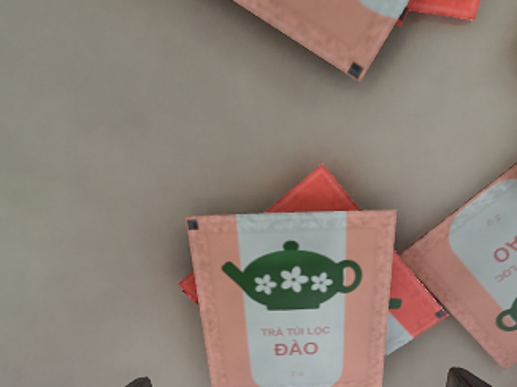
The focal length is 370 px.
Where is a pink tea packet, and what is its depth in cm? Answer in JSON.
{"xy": [305, 278], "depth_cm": 12.1}
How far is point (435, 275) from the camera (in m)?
0.14
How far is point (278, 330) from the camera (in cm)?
12.8
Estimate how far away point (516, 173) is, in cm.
12.2
